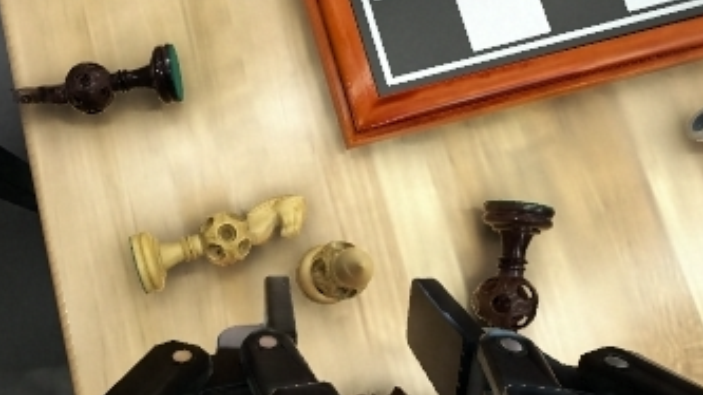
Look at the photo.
- The light wooden knight located at 235,241 or the surface at 435,89: which one is farther away from the camera?
- the surface at 435,89
- Is the surface at 93,102 nearer the camera than the surface at 653,307, or is it the reverse?
- the surface at 93,102
- distance from the light wooden knight located at 235,241 to the surface at 393,106 in centimetres?
- 10.4 centimeters
- Please report the distance between the lens and the surface at 393,106. (in centimetres)
- 28.2 centimeters
- Using depth, how far is the surface at 435,89 from the surface at 336,286 in centimetres?
- 11.8 centimeters
- Give me the range from the camera to the surface at 159,70. (in centimetres)
- 25.3 centimeters
- I need to know which is nearer the camera, the surface at 514,353 or the surface at 336,286.
- the surface at 514,353
